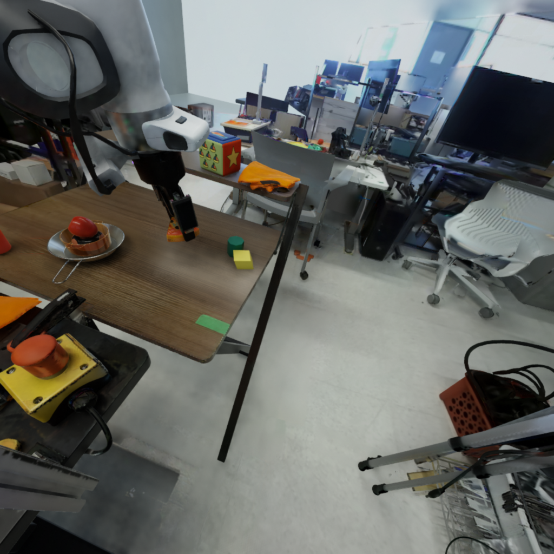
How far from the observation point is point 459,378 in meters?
1.259

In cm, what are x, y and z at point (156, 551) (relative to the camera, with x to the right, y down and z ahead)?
(-34.7, 79.1, 67.5)

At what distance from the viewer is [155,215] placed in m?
0.662

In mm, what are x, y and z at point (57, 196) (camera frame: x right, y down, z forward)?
(-611, -223, 651)

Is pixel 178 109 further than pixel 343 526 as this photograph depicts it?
No

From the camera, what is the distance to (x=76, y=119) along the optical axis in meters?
0.216

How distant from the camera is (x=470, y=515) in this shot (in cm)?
85.0

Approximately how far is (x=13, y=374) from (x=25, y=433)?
74 millimetres

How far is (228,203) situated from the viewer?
2.253m

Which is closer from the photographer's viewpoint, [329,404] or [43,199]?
[43,199]

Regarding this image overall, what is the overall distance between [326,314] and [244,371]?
785 mm

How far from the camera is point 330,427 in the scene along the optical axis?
3.226 ft

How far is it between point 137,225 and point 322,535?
43.31 inches

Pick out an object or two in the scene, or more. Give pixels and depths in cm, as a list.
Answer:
- white chair (488, 226): 137.6 cm
- colourful toy cube (223, 150): 56.8 cm
- grey chair (281, 153): 118.0 cm
- stop button (65, 380): 27.8 cm
- red tomato (80, 226): 47.7 cm
- orange cloth (272, 178): 59.5 cm

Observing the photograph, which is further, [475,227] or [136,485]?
[475,227]

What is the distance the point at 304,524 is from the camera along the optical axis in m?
0.764

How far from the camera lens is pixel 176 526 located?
0.716 m

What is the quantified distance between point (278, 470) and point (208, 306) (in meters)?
0.768
